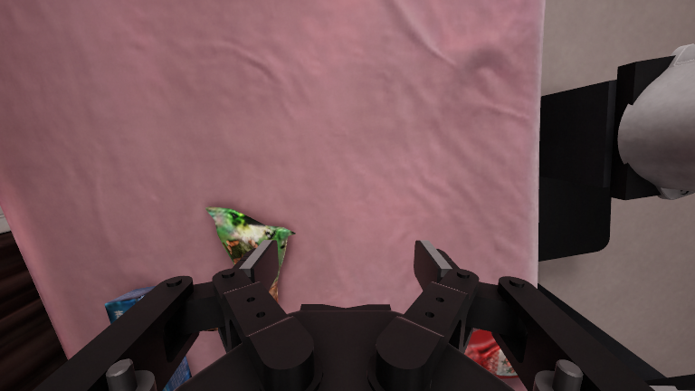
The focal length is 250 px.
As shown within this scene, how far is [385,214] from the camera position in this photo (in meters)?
0.353

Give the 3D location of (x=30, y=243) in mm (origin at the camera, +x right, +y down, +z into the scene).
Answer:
(-448, 68, 357)

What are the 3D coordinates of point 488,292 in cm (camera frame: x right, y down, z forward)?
(5.6, 3.9, 10.1)

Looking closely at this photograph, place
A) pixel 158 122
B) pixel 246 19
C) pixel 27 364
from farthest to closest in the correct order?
pixel 27 364, pixel 158 122, pixel 246 19

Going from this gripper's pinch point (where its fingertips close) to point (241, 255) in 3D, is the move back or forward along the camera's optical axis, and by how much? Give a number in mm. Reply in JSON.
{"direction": "forward", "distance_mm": 170}

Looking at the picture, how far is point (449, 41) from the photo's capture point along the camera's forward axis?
1.010 feet

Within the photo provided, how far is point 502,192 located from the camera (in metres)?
0.348

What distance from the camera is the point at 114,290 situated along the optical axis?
373 millimetres

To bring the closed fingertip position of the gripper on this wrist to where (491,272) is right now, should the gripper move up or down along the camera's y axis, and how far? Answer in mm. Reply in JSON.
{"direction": "down", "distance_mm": 80}

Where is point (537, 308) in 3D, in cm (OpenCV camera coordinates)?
(6.3, 3.7, 8.4)

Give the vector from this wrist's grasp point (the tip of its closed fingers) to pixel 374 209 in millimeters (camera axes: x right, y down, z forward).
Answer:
(38, -15, 197)

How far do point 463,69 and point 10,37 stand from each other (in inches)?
21.61

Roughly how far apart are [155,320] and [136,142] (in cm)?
34.9

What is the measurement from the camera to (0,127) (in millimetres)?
323

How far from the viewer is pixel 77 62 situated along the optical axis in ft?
1.012

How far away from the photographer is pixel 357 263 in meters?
0.368

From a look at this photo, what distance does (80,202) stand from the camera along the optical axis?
1.131ft

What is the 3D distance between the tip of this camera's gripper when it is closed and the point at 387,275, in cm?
24.2

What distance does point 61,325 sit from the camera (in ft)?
1.261

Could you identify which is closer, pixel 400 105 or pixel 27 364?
pixel 400 105

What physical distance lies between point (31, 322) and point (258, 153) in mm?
512

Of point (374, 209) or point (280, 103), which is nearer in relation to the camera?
point (280, 103)

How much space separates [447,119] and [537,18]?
0.153 metres

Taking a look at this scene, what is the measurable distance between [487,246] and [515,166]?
118 millimetres

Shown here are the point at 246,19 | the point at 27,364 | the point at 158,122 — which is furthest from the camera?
the point at 27,364

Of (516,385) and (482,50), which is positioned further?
(516,385)

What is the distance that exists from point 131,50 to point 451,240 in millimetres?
479
